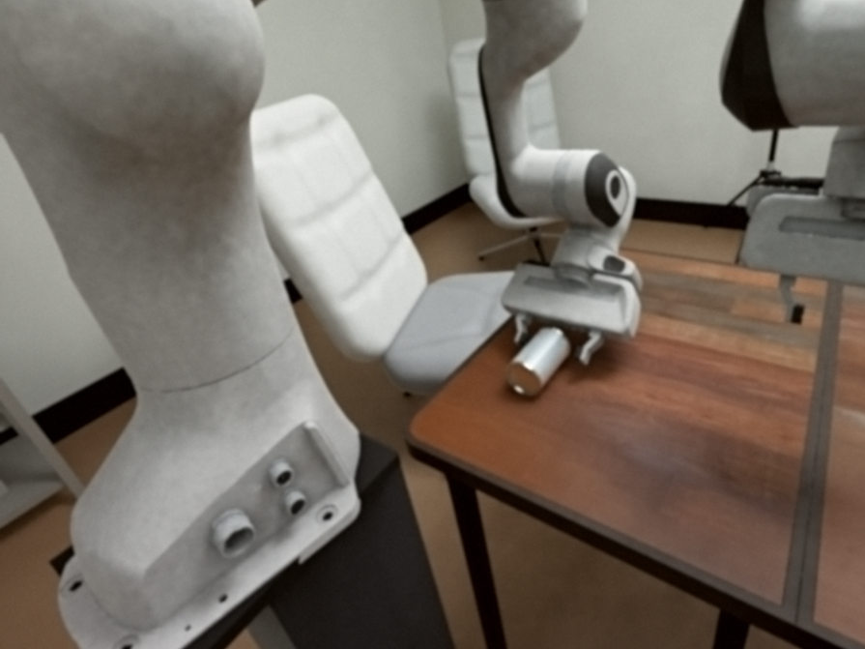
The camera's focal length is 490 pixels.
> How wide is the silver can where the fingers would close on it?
5.1 cm.
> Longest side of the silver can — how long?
10.2 cm.
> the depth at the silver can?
63.3 cm.
